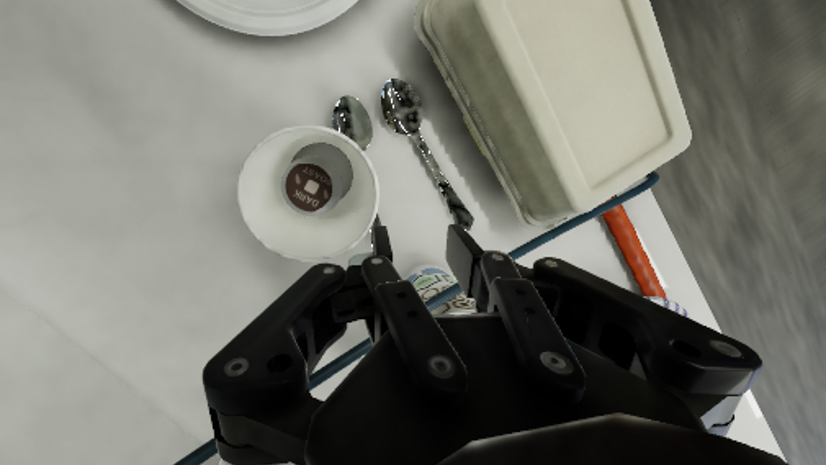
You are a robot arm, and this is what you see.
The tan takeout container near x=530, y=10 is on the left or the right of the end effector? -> right
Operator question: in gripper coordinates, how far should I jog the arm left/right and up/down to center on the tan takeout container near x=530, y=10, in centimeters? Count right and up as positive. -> (+9.1, +13.2)
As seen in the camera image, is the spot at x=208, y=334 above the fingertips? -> no
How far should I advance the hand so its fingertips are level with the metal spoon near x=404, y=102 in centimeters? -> 15.5
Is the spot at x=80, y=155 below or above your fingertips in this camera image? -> above
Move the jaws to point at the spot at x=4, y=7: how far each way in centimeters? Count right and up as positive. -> (-31.9, +14.6)
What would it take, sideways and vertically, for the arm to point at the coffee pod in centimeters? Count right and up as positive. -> (-6.8, +1.5)
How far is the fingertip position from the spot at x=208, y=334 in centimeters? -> 29.4
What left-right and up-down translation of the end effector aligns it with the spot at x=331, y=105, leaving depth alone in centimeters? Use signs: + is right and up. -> (-5.5, +6.9)
